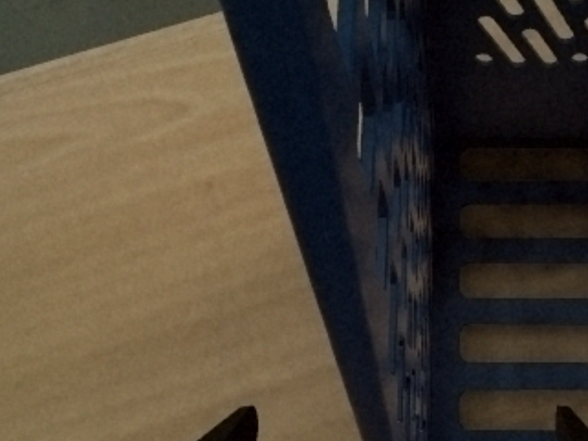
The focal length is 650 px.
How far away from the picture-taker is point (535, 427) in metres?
0.216

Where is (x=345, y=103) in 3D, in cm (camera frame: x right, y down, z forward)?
(0.5, -1.1, 6.1)

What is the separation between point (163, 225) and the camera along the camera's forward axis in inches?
10.94

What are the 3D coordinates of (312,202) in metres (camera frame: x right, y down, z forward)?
(0.002, -0.001, 0.051)

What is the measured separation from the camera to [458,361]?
0.742ft

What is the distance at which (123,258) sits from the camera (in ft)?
0.908

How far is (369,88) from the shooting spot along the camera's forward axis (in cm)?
7.9

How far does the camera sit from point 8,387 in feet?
0.883

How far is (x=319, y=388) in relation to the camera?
9.45 inches

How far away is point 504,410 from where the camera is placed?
22.0 centimetres

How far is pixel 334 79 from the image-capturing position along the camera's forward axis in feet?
0.183
